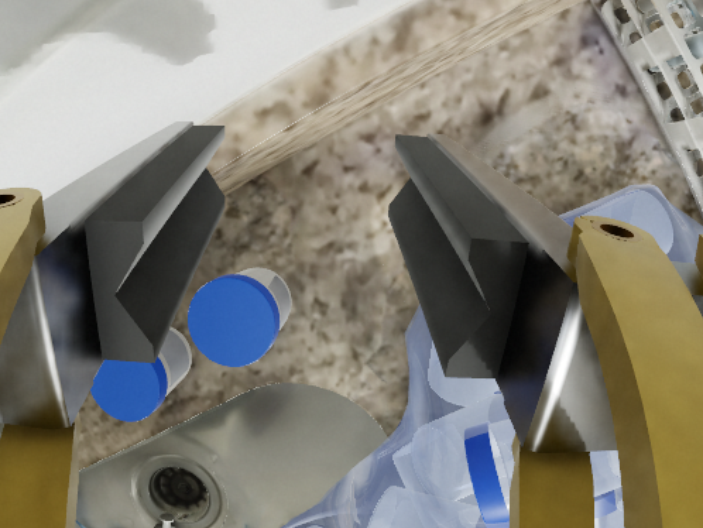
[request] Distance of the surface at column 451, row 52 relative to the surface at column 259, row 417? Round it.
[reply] 38 centimeters.
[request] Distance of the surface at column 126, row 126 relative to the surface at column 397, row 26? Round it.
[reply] 12 centimeters.
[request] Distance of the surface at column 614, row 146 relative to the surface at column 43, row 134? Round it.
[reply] 28 centimeters.
